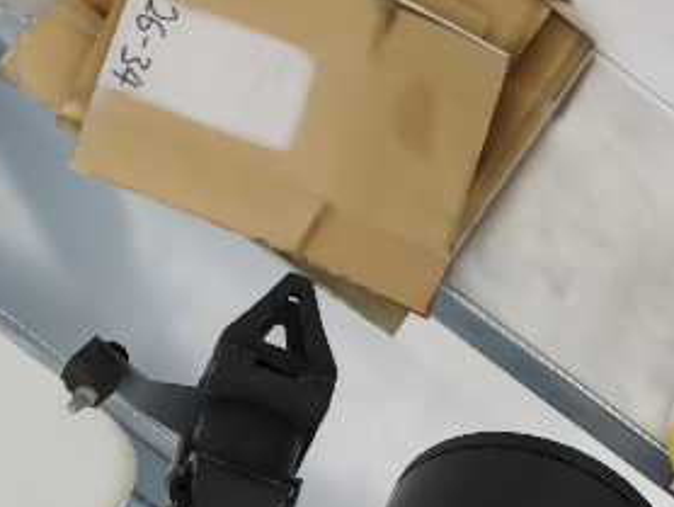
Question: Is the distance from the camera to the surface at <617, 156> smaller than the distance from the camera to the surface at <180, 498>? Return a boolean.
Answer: false

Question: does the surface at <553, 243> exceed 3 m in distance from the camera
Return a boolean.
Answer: false

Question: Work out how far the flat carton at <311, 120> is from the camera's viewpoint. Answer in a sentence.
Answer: In camera coordinates, the flat carton at <311, 120> has a depth of 1.90 m.

